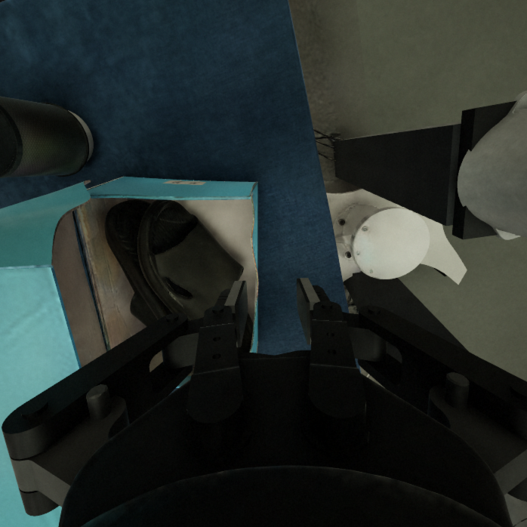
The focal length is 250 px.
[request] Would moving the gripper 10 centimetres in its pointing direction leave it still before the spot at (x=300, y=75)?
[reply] yes
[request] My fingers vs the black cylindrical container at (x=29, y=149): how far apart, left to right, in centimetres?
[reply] left: 24.4 centimetres
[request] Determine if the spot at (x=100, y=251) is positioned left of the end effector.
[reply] yes
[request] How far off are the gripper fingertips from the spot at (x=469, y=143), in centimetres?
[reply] 34.3 centimetres
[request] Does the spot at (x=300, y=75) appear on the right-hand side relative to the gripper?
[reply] yes
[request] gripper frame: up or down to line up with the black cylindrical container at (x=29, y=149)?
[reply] up
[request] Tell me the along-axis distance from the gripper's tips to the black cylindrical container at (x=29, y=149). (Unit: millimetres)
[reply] 125 millimetres
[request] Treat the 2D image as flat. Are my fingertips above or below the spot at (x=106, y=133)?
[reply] below
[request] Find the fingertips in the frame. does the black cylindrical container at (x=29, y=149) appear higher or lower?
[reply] higher
